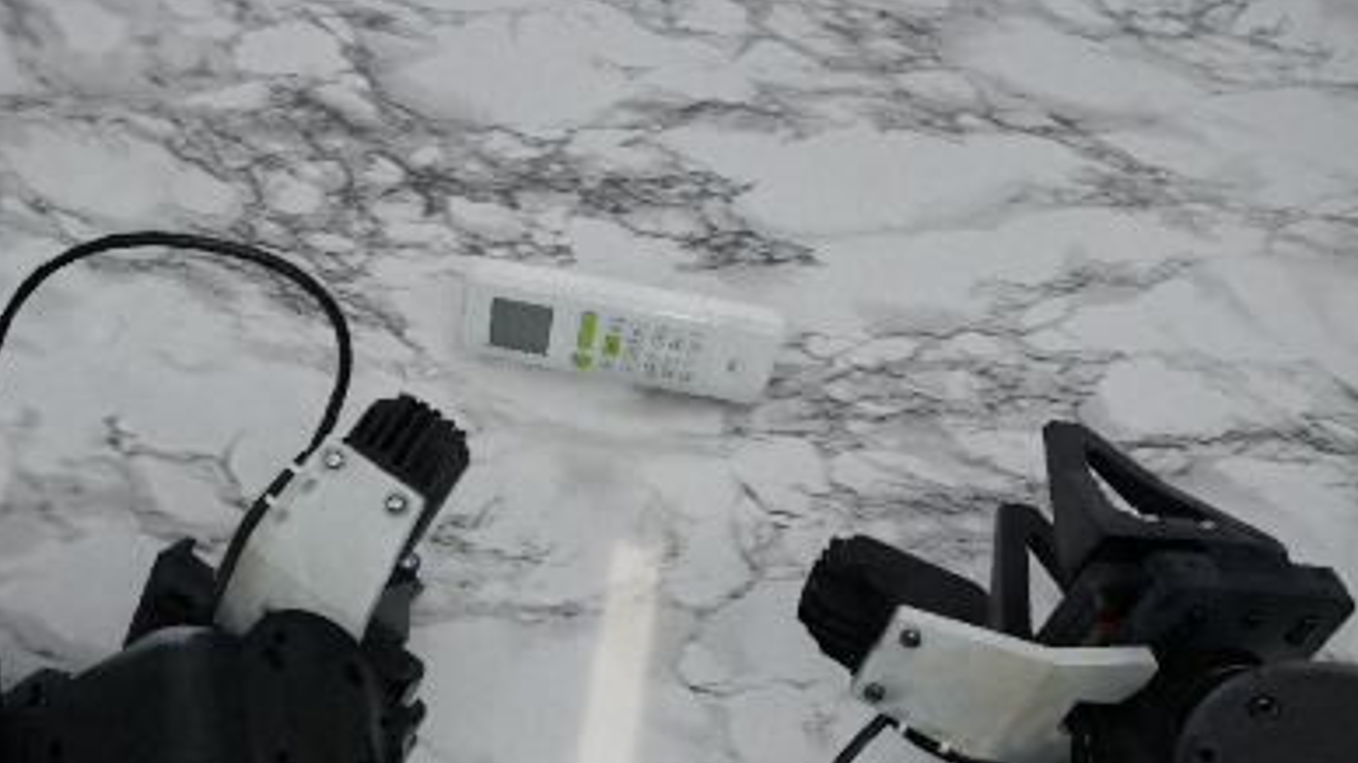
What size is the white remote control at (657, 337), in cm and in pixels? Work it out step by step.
Actual size ≈ 13.8 cm
Edges: (462, 302), (776, 359)
Size in the image = √((776 − 462)² + (359 − 302)²) = 319 px
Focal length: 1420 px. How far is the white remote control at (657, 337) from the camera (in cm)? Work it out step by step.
Depth = focal length × actual size ÷ size in the image = 1420 × 13.8 ÷ 319 = 61.4 cm
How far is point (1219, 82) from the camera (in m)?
0.794
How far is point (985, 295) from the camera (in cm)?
69.6
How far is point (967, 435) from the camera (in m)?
0.651
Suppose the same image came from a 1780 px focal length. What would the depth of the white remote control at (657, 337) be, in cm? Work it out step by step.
Depth = focal length × actual size ÷ size in the image = 1780 × 13.8 ÷ 319 = 77.0 cm
